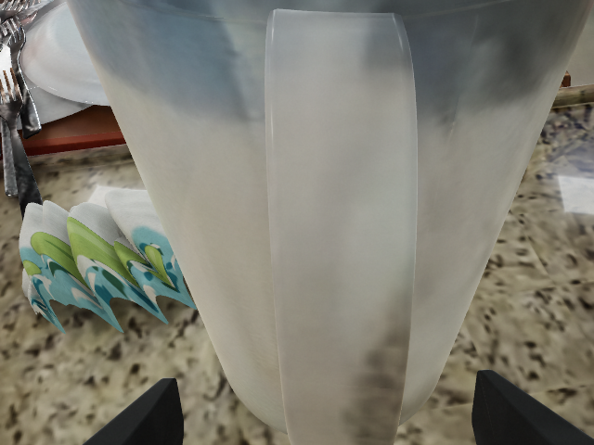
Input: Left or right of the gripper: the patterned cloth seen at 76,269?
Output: Left
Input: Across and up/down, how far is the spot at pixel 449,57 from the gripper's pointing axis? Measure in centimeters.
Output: Right 2.5 cm, up 6.3 cm
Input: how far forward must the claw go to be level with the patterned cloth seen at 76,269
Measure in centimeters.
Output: About 20.1 cm
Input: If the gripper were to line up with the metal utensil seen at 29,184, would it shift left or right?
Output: Left
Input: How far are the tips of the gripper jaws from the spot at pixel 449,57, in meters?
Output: About 0.075 m
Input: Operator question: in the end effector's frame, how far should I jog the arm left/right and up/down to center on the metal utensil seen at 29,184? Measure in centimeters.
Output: Left 21.4 cm, down 7.5 cm
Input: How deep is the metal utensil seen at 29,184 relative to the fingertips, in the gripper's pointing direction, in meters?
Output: About 0.303 m
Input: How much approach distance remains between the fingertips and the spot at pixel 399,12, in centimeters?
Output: About 2.2 cm
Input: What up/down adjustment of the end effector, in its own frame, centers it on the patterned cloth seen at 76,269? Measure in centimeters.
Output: Down 8.9 cm
